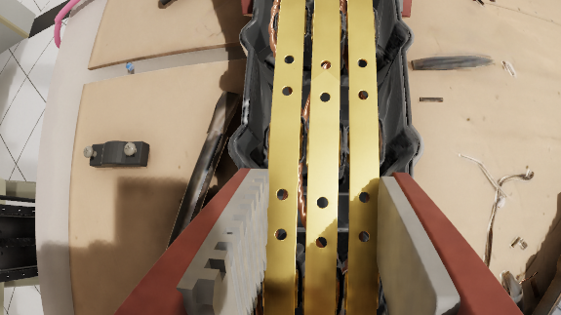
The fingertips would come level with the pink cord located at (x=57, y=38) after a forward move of eighty-nine millimetres.
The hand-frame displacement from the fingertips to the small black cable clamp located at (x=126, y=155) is seventy-six millimetres left, four millimetres up and thirty-five millimetres forward.
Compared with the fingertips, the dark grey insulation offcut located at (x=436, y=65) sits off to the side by forty-six millimetres right.
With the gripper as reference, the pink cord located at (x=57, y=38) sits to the left.
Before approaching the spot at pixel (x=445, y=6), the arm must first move fifty-seven millimetres right and sixty-six millimetres up.
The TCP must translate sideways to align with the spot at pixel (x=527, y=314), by ninety-one millimetres right.
